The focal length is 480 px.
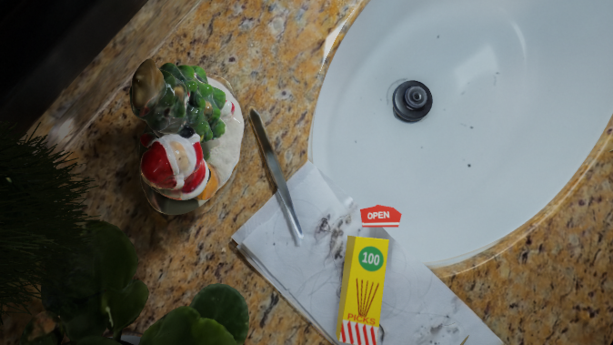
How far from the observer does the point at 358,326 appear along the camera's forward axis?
0.360 meters

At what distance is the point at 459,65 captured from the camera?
0.589 meters

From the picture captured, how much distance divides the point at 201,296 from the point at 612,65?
0.452 m

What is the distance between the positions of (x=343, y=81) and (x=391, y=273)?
230mm

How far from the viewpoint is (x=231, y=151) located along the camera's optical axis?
0.392m

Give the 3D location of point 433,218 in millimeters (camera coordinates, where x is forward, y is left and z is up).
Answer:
(521, -138, -50)

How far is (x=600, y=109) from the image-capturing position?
0.469 meters

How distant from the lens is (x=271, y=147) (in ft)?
1.317

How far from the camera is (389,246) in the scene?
1.314 feet

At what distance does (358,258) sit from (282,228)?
0.227ft

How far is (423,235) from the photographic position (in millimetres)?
492

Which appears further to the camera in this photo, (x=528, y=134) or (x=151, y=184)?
(x=528, y=134)

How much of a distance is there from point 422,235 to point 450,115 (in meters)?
0.173

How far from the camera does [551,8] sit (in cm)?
53.7

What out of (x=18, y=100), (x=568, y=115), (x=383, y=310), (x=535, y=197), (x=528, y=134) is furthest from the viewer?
(x=528, y=134)

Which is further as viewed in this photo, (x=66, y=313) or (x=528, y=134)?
(x=528, y=134)

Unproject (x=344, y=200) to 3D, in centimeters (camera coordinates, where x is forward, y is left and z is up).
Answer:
(40.3, -3.2, -2.4)

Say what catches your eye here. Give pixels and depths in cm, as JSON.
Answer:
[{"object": "round metal drain stopper", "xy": [407, 98], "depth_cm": 56.7}, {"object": "metal tweezers", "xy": [280, 185], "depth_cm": 39.6}]
